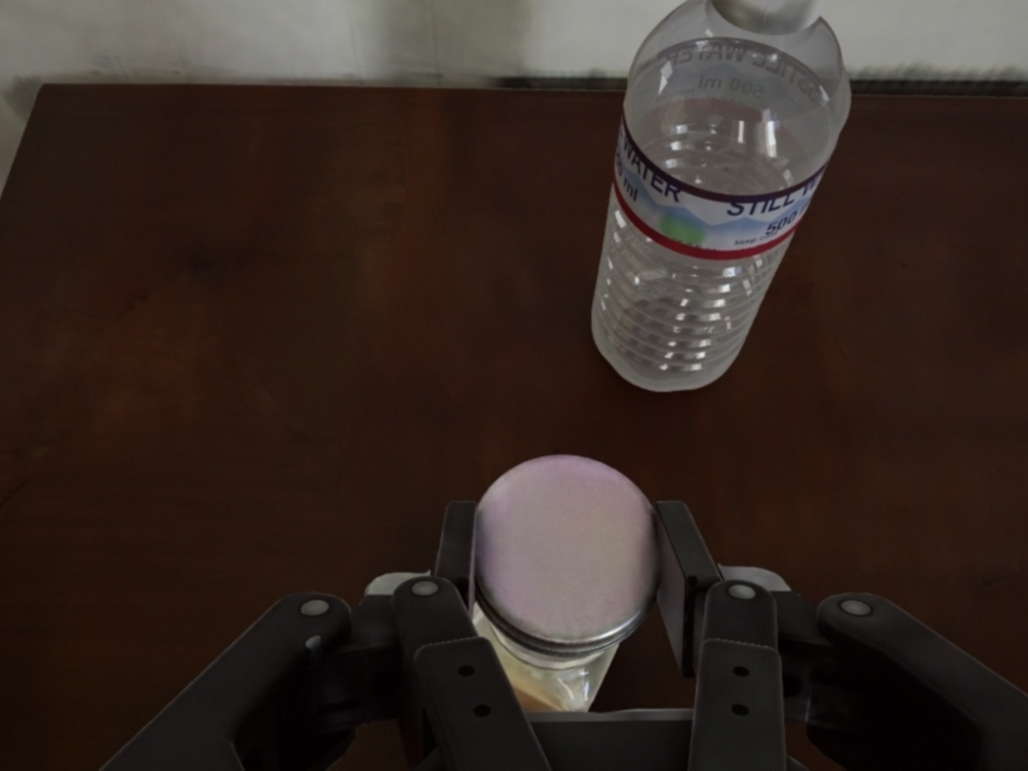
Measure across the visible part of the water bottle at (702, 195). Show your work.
Real size: about 6.1 cm
Opposite edges: (613, 176), (802, 218)
Size in pixels = sqrt((802 - 613)^2 + (218 - 176)^2) = 194 px
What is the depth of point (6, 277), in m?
0.41
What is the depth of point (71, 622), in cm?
33.7
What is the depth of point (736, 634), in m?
0.15
